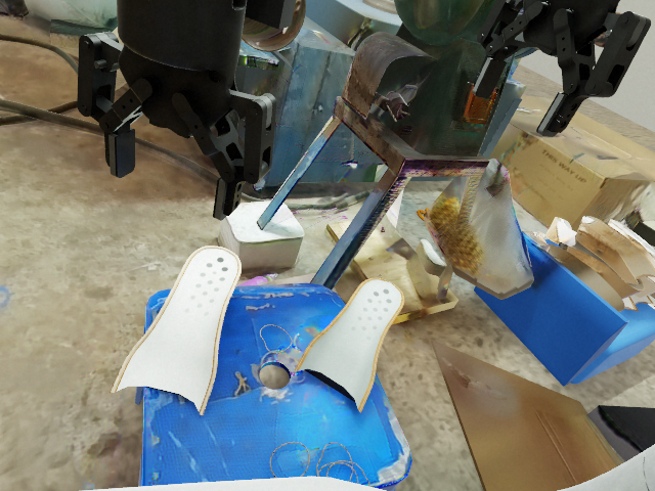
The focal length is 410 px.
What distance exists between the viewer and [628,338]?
2.677 feet

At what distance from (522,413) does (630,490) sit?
487 mm

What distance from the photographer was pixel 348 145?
41.84 inches

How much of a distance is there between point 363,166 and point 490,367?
0.604m

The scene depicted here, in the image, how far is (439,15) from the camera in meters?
0.519

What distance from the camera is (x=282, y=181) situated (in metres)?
1.042

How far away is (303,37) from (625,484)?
2.995 feet

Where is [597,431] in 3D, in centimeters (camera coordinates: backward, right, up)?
(-76.3, 49.9, -34.4)

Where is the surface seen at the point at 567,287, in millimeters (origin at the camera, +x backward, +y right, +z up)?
(-762, 444, -79)

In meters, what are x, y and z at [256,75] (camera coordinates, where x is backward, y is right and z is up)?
(-1.039, -0.179, 0.430)

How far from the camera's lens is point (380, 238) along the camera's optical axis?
3.353ft

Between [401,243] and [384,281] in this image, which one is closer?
[384,281]

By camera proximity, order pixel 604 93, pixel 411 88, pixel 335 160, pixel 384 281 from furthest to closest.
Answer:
1. pixel 335 160
2. pixel 411 88
3. pixel 384 281
4. pixel 604 93

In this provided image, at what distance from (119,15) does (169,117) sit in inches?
2.62

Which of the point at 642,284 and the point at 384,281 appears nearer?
the point at 384,281

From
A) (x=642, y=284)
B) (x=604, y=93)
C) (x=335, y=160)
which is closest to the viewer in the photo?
(x=604, y=93)

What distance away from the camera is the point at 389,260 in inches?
37.89

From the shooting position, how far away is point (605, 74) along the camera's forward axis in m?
0.321

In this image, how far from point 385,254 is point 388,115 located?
1.270 ft

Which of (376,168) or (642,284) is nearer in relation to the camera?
(642,284)

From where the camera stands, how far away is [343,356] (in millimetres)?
454

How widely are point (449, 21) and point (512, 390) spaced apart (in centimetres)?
64.6

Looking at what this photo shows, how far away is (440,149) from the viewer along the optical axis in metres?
0.632
